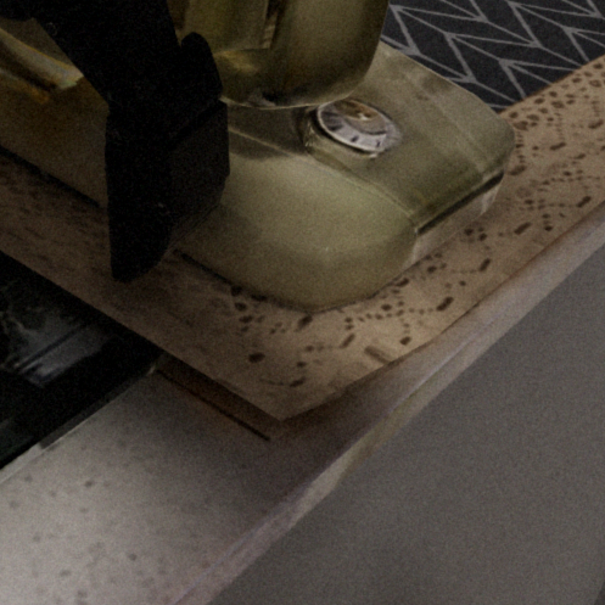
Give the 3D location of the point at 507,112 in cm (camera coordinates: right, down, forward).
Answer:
(8.3, -7.7, 65.4)

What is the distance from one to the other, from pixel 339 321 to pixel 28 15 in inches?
6.05

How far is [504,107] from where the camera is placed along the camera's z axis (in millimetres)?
657

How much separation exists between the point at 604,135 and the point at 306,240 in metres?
0.20

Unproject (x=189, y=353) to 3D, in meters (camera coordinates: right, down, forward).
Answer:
(-0.035, 0.016, 0.479)

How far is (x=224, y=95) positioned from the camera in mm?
520

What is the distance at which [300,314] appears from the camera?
1.693 feet

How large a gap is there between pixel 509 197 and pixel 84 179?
164 mm

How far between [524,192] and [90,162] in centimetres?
17.1

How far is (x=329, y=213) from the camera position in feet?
1.69

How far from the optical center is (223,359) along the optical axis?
480mm

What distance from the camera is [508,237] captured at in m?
0.58

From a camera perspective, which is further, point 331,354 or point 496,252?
point 496,252

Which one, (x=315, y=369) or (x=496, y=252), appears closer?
(x=315, y=369)

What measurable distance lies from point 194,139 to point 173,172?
0.037 ft

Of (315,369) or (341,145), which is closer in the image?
(315,369)

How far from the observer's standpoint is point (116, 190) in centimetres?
47.0

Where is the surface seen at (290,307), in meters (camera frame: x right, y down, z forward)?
(-0.004, 0.002, 0.518)

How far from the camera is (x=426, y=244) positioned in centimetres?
54.6

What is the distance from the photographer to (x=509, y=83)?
0.68m
